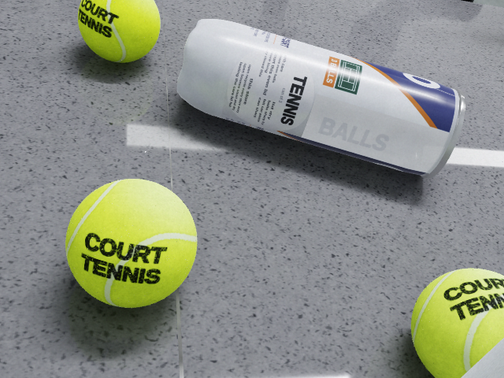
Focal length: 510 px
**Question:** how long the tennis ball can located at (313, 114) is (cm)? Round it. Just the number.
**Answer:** 21

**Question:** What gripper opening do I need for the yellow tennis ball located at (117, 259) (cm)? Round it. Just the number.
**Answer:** 6

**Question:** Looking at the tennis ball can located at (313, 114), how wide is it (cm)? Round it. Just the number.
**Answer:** 7

